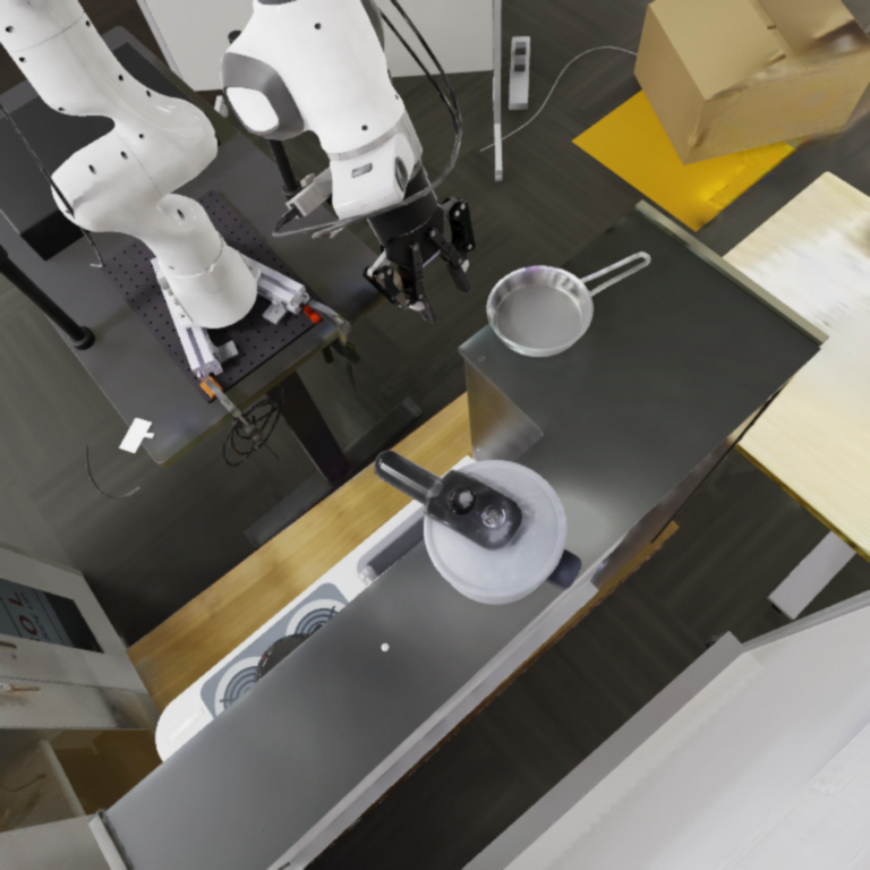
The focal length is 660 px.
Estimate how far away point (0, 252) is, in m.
1.103
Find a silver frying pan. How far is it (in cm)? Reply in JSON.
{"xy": [521, 298], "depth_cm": 80.7}
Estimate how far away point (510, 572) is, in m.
0.585
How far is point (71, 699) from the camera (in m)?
1.453
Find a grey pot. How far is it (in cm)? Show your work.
Position in the image: (565, 566)
Edges: (556, 587), (575, 555)
Span in the image = sqrt((575 - 556)^2 + (587 - 555)^2) = 37 px
True span ≈ 3.4 cm
Depth = focal length * true span / span in the image = 660 * 3.4 / 37 = 60.6 cm
